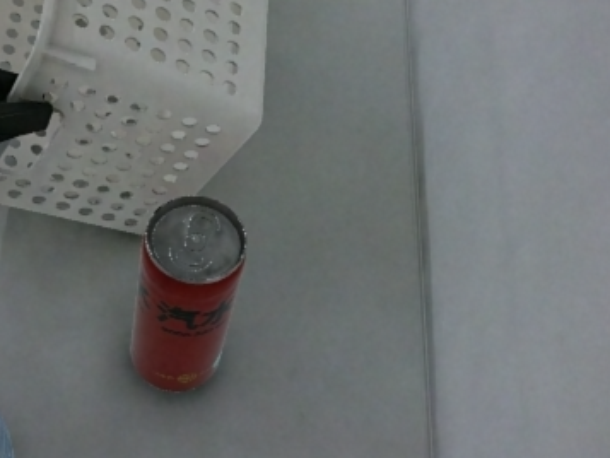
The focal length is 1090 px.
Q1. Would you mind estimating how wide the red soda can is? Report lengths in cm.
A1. Just about 5.5 cm.

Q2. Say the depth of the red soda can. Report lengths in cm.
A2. I'd estimate 62.4 cm.

